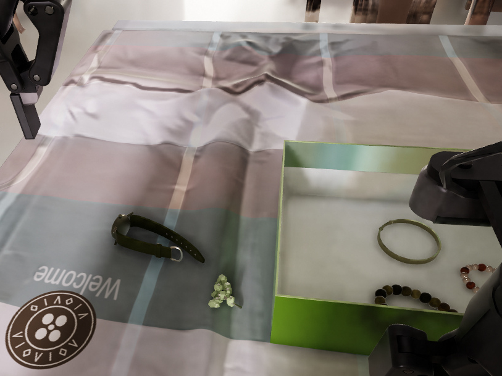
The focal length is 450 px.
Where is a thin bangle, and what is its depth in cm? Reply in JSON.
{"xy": [425, 227], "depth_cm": 46.9}
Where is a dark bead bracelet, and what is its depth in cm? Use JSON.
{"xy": [444, 307], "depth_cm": 39.7}
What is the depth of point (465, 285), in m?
0.420
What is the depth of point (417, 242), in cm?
46.0
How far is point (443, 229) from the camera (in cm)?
46.9
